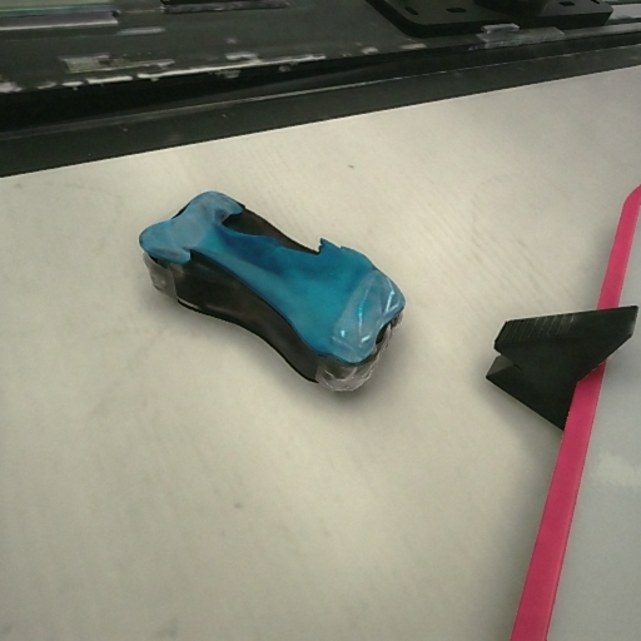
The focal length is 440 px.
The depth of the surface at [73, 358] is 0.119 meters.
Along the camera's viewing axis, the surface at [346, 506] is 0.109 meters out.
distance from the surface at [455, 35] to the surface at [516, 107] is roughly 0.074 meters
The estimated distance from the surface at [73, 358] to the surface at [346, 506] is 0.082 meters.
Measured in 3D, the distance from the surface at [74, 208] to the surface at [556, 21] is 0.343 meters.
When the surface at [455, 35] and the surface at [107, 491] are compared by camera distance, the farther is the surface at [455, 35].
